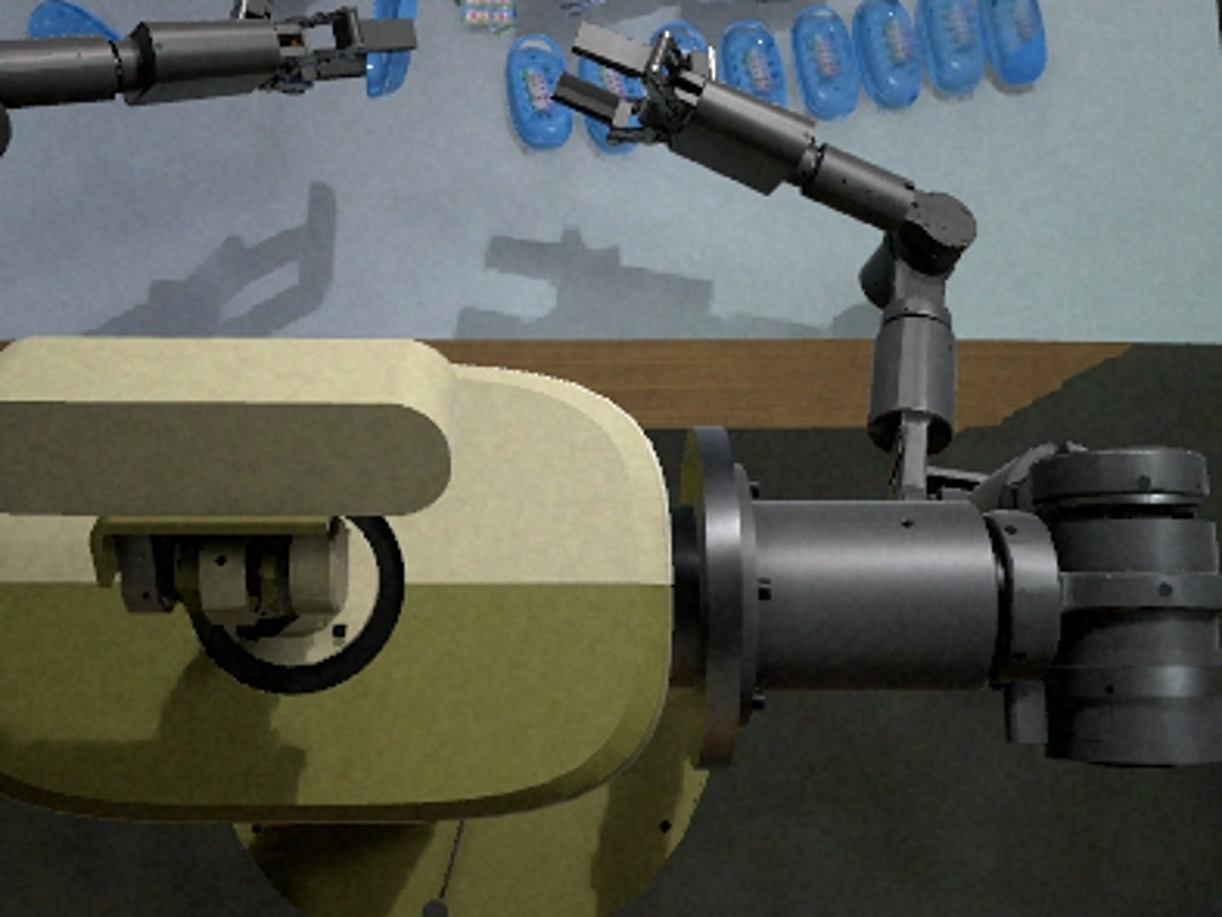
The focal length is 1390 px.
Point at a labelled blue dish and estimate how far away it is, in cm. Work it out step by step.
Position in the image: (834, 63)
Edges: (813, 6), (836, 120)
Size in the image = sqrt((836 - 813)^2 + (120 - 6)^2) = 116 px
True size ≈ 11.1 cm
Depth = focal length * true size / size in the image = 1390 * 11.1 / 116 = 133.0 cm
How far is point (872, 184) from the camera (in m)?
1.118
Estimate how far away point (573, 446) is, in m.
0.596
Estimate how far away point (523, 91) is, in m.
1.278
